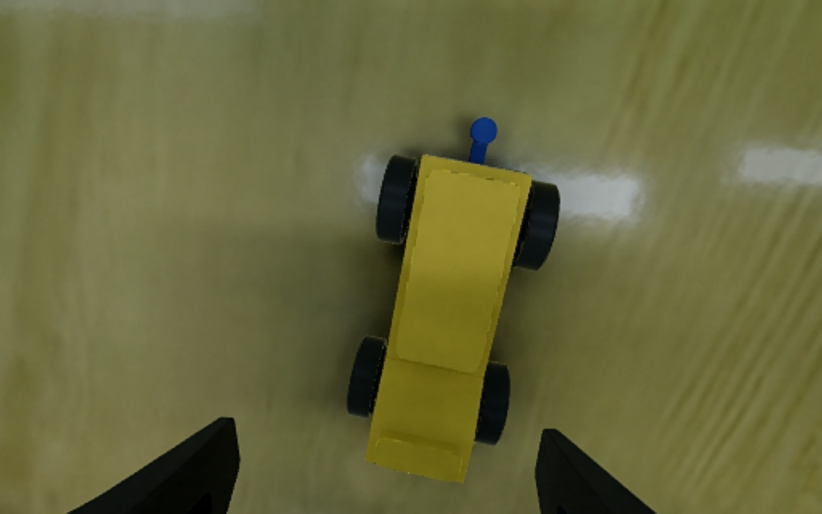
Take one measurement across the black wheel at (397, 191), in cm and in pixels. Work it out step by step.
Actual size ≈ 2.6 cm
Opposite edges: (387, 242), (405, 156)
Size in the image = √((405 − 387)² + (242 − 156)²) = 88 px
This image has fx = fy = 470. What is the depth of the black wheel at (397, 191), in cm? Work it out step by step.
Depth = focal length × actual size ÷ size in the image = 470 × 2.6 ÷ 88 = 13.9 cm
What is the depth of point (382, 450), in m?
0.137
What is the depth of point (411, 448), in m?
0.136
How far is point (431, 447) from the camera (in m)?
0.135
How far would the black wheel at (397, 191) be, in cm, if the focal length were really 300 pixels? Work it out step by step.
Depth = focal length × actual size ÷ size in the image = 300 × 2.6 ÷ 88 = 8.9 cm
